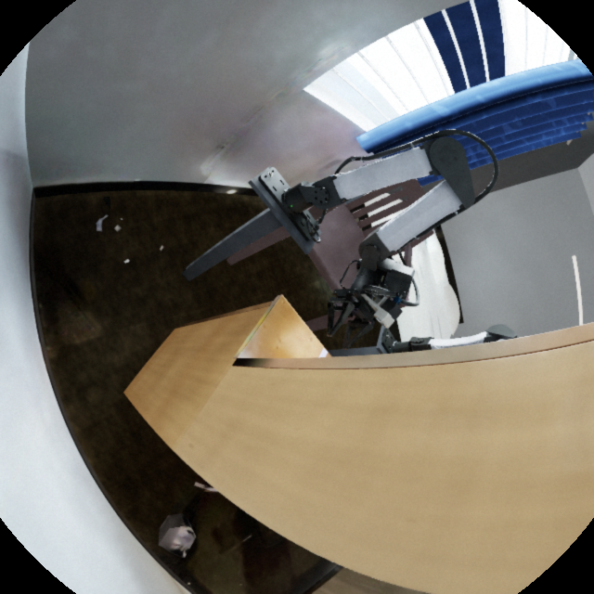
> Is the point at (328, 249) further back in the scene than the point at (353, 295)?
yep
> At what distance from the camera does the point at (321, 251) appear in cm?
102.4 centimetres
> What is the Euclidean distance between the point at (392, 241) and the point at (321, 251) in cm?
56.3 centimetres
